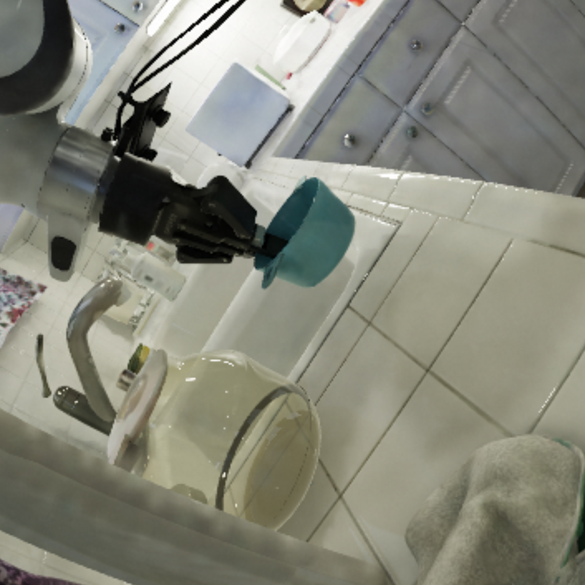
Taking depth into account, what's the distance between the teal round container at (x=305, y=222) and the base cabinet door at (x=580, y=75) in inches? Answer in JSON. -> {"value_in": 57.3}
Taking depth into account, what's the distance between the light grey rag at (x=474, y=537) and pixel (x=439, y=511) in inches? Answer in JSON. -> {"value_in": 1.8}
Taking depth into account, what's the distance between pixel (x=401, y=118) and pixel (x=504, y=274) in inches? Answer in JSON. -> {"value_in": 43.3}
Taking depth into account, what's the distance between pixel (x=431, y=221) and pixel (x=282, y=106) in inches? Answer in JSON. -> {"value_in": 38.6}
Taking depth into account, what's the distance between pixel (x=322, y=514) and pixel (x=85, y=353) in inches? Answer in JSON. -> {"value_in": 23.3}
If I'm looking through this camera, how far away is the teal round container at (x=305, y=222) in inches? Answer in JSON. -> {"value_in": 17.4}
